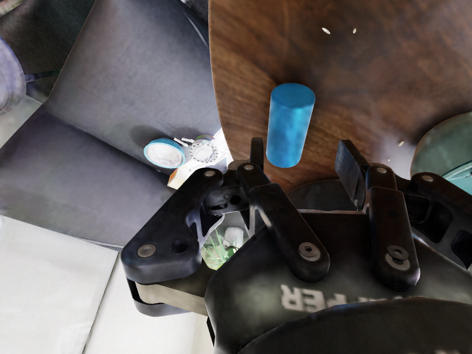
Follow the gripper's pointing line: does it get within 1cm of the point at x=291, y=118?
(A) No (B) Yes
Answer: (A) No
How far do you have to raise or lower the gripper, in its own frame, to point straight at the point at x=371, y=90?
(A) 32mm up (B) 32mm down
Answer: (A) 32mm up
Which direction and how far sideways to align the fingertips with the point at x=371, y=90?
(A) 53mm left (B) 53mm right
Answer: (B) 53mm right
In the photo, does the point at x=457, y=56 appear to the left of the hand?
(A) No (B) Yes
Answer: (A) No
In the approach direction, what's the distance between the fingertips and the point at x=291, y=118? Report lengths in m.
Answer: 0.006m
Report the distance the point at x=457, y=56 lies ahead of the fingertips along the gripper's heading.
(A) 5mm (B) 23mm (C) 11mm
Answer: (B) 23mm
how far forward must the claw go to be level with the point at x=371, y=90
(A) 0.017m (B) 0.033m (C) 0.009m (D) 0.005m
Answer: (B) 0.033m
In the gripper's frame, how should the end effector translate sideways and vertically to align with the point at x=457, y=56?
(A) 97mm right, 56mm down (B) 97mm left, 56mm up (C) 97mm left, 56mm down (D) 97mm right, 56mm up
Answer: (D) 97mm right, 56mm up
